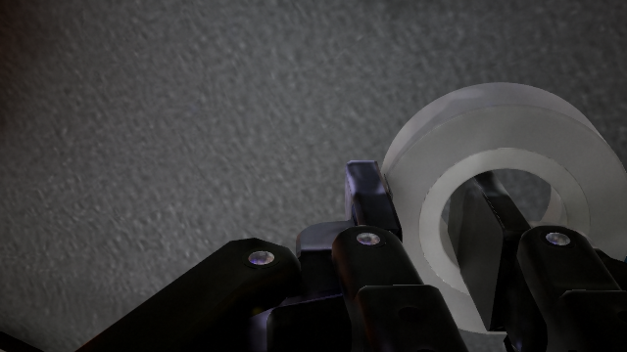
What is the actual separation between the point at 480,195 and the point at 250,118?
0.525ft

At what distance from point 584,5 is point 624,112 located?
4.3 cm

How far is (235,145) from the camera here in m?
0.303

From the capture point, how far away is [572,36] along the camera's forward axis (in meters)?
0.270

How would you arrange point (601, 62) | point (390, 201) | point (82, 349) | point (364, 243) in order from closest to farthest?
1. point (82, 349)
2. point (364, 243)
3. point (390, 201)
4. point (601, 62)

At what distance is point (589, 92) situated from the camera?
27.7 centimetres

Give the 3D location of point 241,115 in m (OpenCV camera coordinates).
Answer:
(-0.028, -0.024, 0.298)

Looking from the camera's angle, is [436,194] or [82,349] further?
[436,194]

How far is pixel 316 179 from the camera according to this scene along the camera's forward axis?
0.303 m

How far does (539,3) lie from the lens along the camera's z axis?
0.267 metres

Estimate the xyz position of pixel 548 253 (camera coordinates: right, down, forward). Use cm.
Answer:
(3.8, 1.3, 12.3)

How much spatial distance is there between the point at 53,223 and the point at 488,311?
0.777 feet

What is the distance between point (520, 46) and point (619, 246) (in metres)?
0.129

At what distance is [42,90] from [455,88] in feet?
0.547

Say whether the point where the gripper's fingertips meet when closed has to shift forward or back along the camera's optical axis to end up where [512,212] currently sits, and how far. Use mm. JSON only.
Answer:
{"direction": "back", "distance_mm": 30}

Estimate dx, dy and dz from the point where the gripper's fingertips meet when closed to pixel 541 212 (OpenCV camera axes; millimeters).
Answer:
(66, 9, 122)

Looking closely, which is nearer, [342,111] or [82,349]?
[82,349]

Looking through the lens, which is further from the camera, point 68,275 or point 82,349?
point 68,275

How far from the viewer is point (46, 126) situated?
1.039ft

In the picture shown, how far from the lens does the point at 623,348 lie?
0.300 feet

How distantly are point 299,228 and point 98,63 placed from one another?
105 mm

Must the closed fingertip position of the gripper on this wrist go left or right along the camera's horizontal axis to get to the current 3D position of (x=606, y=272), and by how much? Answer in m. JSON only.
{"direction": "right", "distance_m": 0.022}

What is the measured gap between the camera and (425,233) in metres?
0.163

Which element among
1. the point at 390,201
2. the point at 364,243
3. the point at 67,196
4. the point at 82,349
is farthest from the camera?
the point at 67,196

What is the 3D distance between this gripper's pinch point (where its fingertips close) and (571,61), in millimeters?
131

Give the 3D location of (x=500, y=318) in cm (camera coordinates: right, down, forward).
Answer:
(3.5, 2.7, 14.2)

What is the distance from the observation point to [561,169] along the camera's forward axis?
0.155 m
